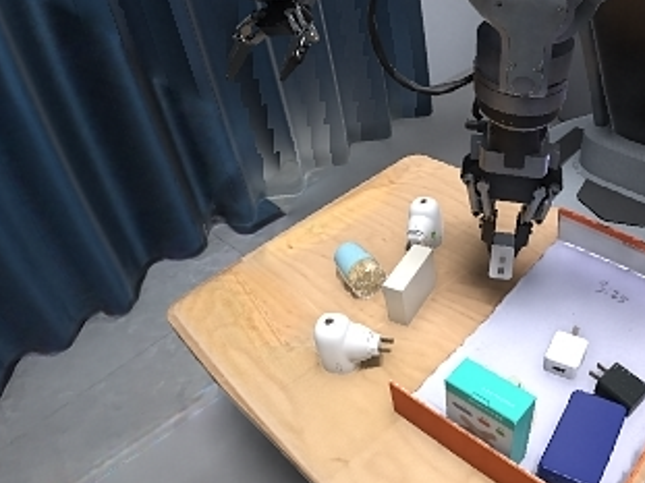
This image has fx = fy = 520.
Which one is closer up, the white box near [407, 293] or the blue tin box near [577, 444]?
The blue tin box is nearer the lens.
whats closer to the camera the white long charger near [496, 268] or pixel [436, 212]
The white long charger near [496, 268] is closer.
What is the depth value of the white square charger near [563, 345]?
About 45.1 cm from the camera.
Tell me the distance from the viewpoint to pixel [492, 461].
Maybe 37.2 cm.
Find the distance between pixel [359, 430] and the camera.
It's 46.1 cm away.
